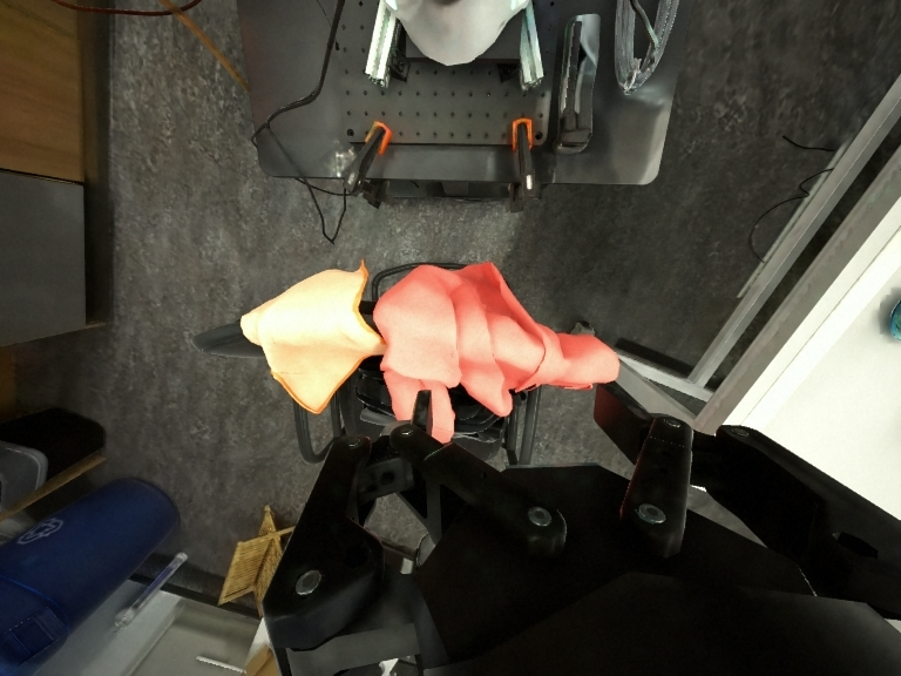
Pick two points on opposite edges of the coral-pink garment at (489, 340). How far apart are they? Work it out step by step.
Actual span ≈ 25.4 cm
Edges: (462, 268), (511, 399)
Span in the image = sqrt((511 - 462)^2 + (399 - 268)^2) = 140 px
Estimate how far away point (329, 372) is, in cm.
43.0
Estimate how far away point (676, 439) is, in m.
0.100
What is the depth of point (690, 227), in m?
1.140
